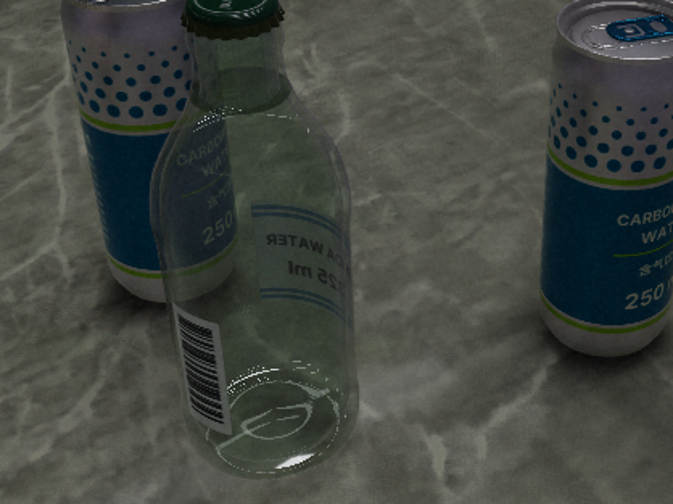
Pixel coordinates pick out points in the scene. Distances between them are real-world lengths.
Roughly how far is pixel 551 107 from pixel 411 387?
0.392ft

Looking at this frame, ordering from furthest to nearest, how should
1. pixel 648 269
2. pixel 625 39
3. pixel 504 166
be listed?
1. pixel 504 166
2. pixel 648 269
3. pixel 625 39

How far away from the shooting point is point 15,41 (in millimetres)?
698

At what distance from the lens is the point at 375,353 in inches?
18.57

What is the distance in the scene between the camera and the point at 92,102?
0.447 metres

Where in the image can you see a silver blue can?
(638, 116)

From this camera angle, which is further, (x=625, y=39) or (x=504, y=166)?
(x=504, y=166)

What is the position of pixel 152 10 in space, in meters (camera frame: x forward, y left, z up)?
(0.422, 0.063, 0.084)

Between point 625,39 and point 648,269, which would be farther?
point 648,269

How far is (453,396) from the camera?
0.450 m

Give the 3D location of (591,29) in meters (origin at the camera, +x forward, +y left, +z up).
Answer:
(0.402, -0.088, 0.077)

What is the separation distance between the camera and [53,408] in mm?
460

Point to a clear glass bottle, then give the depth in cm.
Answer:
(248, 404), 39.6 cm

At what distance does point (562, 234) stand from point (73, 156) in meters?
0.268

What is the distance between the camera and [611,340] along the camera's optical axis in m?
0.450

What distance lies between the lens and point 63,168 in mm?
590

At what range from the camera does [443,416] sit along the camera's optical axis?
0.442 metres

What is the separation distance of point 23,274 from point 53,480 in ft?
0.396

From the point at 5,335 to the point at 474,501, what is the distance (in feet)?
0.660
